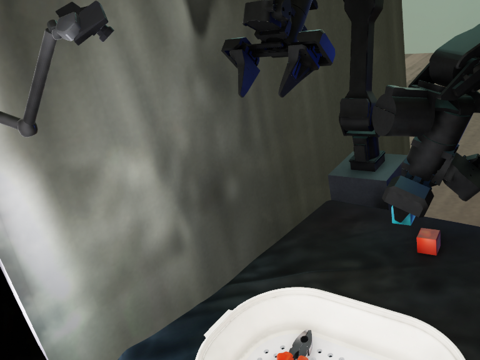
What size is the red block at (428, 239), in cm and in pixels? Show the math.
Physical size ≈ 4.2 cm
Opposite edges: (427, 254), (430, 228)
Apparent size = √((430 − 427)² + (254 − 228)²) = 26 px
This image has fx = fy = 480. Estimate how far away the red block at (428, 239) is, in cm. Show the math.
Depth = focal length × physical size ÷ apparent size = 480 × 4.2 ÷ 26 = 77.5 cm
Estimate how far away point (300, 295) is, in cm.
66.4
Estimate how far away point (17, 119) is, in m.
0.576
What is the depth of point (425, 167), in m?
0.692
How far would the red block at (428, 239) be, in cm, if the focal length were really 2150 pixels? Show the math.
Depth = focal length × physical size ÷ apparent size = 2150 × 4.2 ÷ 26 = 347.3 cm
